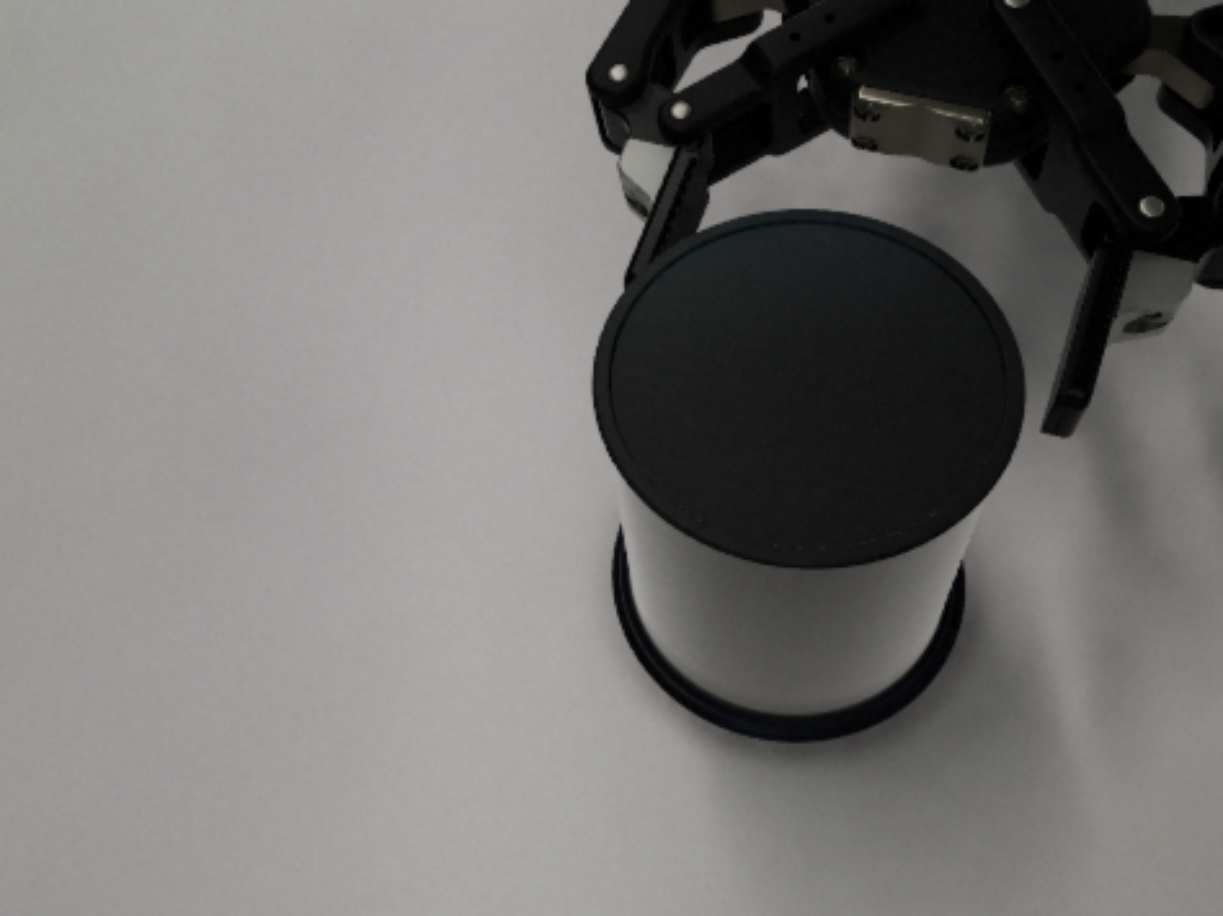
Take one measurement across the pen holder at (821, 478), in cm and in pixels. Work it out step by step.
True size ≈ 7.6 cm
Opposite edges: (593, 411), (972, 527)
Size in the image = √((972 − 593)² + (527 − 411)²) = 396 px
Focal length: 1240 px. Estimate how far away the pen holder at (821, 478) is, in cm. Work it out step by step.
Distance = focal length × true size / size in the image = 1240 × 7.6 / 396 = 23.8 cm
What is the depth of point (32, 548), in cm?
36.8
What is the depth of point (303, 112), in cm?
44.7
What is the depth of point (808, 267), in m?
0.259
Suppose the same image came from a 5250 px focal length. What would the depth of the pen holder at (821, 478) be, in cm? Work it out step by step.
Distance = focal length × true size / size in the image = 5250 × 7.6 / 396 = 100.8 cm
